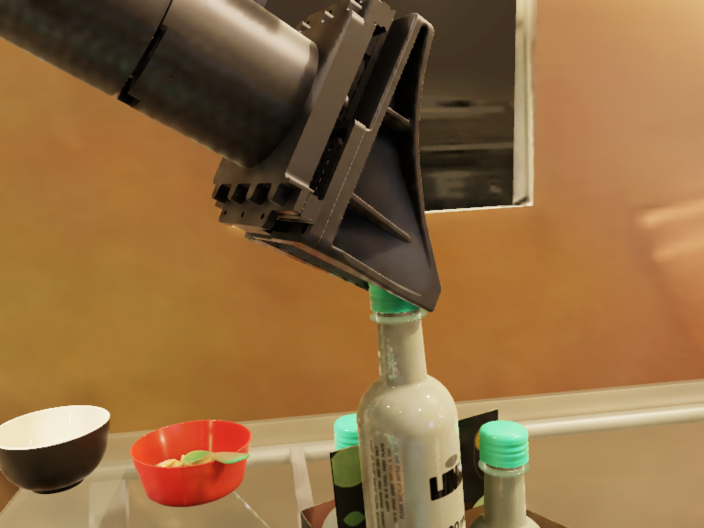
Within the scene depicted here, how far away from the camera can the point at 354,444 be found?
1.156 ft

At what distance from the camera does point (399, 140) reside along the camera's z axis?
0.881 ft

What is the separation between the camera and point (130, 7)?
0.671ft

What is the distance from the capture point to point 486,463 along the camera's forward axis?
1.112 ft

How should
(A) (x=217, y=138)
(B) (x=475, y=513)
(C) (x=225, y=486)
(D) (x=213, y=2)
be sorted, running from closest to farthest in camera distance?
1. (D) (x=213, y=2)
2. (A) (x=217, y=138)
3. (B) (x=475, y=513)
4. (C) (x=225, y=486)

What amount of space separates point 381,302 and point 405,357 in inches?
1.09

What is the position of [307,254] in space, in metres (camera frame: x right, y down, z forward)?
(-0.020, -0.004, 0.292)

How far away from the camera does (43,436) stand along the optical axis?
2.350 feet

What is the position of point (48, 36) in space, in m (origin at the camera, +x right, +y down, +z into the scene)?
(-0.096, -0.072, 0.205)

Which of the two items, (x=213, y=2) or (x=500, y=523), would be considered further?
(x=500, y=523)

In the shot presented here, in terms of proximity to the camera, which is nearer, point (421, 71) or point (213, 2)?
point (213, 2)

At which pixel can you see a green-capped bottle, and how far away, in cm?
(397, 416), 28.9 cm

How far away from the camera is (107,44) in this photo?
0.21 m

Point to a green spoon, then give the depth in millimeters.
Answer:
(235, 457), 576 millimeters

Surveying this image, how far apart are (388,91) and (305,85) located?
31mm

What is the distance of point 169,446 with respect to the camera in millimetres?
696

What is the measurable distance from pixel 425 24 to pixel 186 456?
22.59 inches

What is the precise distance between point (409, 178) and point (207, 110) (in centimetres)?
8.8

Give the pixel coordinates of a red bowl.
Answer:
[193, 489]

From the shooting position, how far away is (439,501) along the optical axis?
0.29 m
